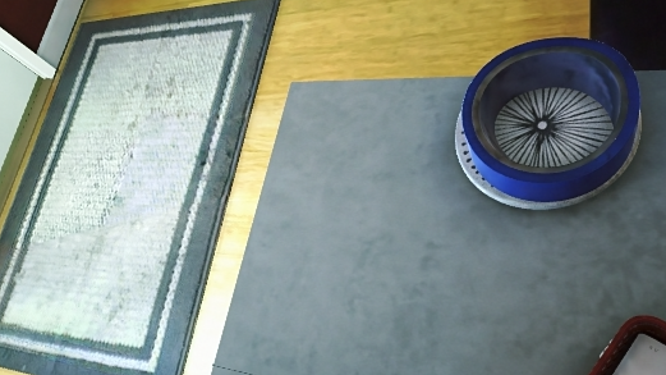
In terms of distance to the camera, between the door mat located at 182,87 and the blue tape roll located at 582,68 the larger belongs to the door mat.
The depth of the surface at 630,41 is 639 mm.
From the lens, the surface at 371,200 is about 394 mm away.
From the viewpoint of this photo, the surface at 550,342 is 318 mm away.
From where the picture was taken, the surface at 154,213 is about 1466 mm away.
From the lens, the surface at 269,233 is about 413 mm away.
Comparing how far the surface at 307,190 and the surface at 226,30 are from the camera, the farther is the surface at 226,30.
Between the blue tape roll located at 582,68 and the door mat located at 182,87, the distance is 1397 mm.
